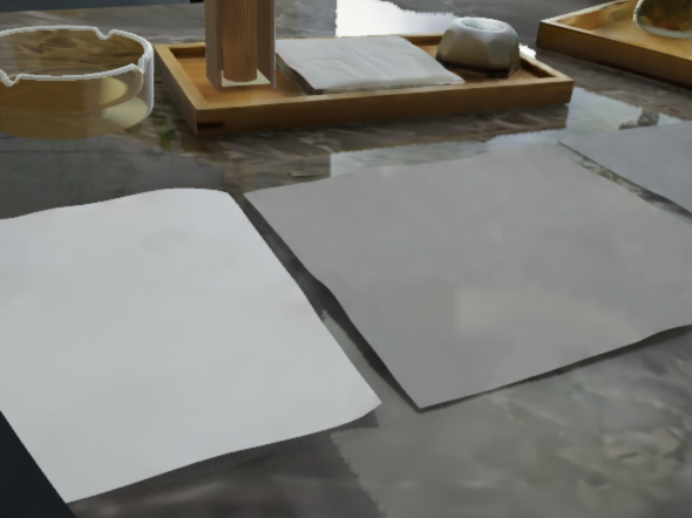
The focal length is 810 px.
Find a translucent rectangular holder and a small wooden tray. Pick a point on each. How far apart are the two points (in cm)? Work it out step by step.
Translucent rectangular holder: pixel (251, 11), depth ≈ 52.5 cm
Small wooden tray: pixel (260, 104), depth ≈ 50.4 cm
Offset in the image plane ≈ 6.5 cm
Depth offset = 52.5 - 50.4 = 2.1 cm
Distance = √(offset in the image plane² + depth offset²) = √(6.5² + 2.1²) = 6.8 cm
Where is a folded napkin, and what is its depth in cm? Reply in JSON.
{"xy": [416, 69], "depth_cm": 57.4}
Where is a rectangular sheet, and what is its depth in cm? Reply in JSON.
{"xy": [409, 270], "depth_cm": 37.3}
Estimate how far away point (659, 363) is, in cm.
33.3
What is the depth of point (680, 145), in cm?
55.2
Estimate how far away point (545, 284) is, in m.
0.373
